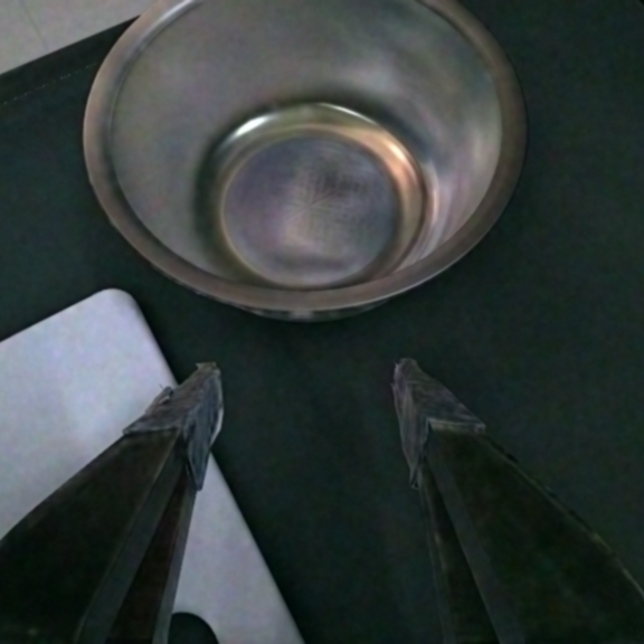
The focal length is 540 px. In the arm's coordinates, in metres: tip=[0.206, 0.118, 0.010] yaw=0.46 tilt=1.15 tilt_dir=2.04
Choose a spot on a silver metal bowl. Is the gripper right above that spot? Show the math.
Silver metal bowl: pixel (209, 169)
Where the gripper would land: (309, 399)
Offset right in the image: about -0.037 m
Offset up in the image: about 0.085 m
Image right, in the arm's axes = (cos(yaw), sin(yaw)) = (cos(0.46), sin(0.46)) = (0.896, 0.444)
Image up, in the arm's axes = (-sin(yaw), cos(yaw)) = (-0.444, 0.896)
Move = offset right * image right + offset up * image up = -0.037 * (0.896, 0.444) + 0.085 * (-0.444, 0.896) = (-0.071, 0.060) m
Goal = tip + move = (0.206, 0.118) + (-0.071, 0.060) = (0.135, 0.178) m
Length of the move = sqrt((-0.071)^2 + 0.060^2) = 0.093 m
Lined up (within 0.02 m)? 0.093 >= 0.02, so no
